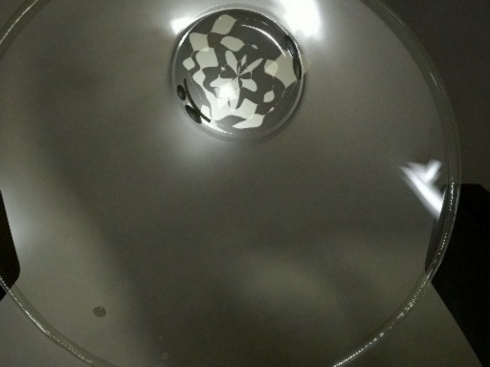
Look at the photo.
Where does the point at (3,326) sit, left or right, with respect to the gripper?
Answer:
Left
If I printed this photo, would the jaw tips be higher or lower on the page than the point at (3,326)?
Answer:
Higher
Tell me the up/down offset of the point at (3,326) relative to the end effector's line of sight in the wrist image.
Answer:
Down 13.9 cm
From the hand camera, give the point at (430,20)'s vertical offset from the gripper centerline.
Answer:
Up 3.3 cm
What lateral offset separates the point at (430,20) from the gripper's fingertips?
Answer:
Right 8.9 cm
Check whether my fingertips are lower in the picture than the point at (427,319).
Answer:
No
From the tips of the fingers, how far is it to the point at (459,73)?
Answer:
About 16.3 cm
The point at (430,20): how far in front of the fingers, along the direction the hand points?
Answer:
About 12.4 cm
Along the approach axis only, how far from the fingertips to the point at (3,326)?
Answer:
About 11.9 cm
